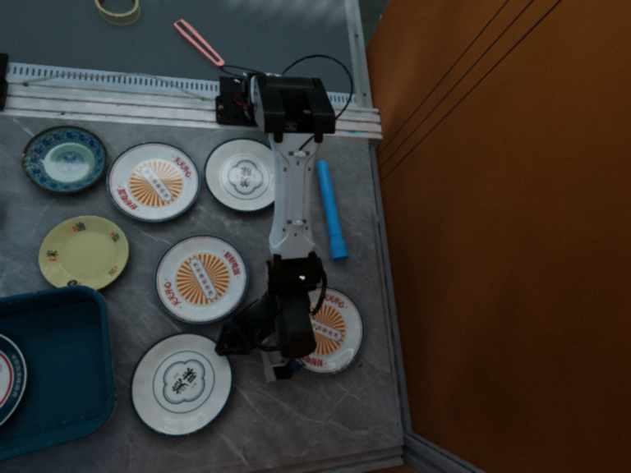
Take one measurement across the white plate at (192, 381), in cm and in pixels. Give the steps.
Real span ~ 17.9 cm
Edges: (146, 349), (216, 419)
Span in pixels = sqrt((216 - 146)**2 + (419 - 349)**2) = 99 px
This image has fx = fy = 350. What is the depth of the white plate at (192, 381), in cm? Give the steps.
Distance from the camera = focal length * real span / span in pixels = 350 * 17.9 / 99 = 63.3 cm
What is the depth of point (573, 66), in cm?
40.8
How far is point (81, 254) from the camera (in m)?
0.666
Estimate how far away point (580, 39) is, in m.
0.399
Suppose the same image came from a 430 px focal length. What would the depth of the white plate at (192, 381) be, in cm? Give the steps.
Distance from the camera = focal length * real span / span in pixels = 430 * 17.9 / 99 = 77.7 cm
